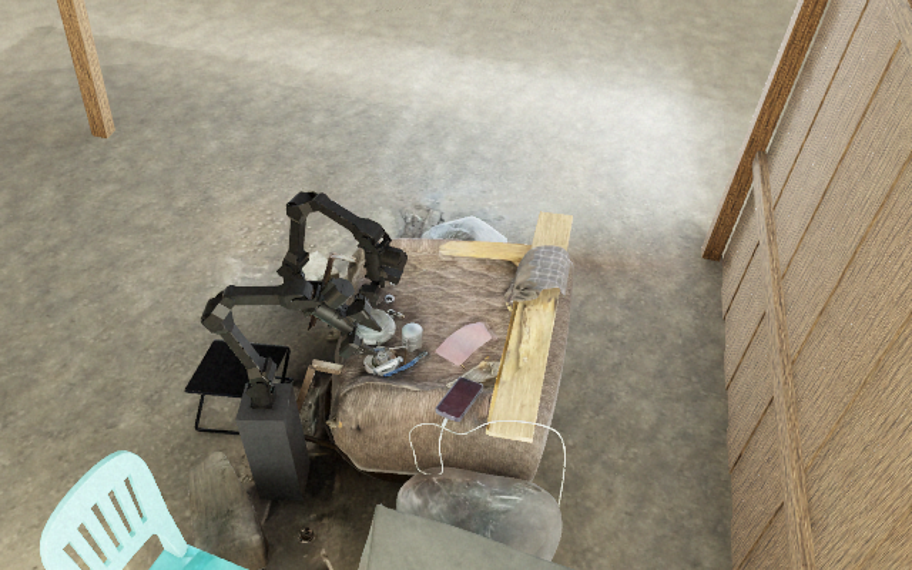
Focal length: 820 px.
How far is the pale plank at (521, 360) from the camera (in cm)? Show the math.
Real size ≈ 11.7 cm
Edge pixels: (505, 358), (545, 365)
Size in the image = √((545 - 505)² + (365 - 358)²) = 41 px
Depth = focal length × real size / size in the image = 820 × 11.7 / 41 = 234.0 cm
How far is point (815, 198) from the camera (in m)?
2.54
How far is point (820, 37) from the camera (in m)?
2.89
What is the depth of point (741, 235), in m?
3.43
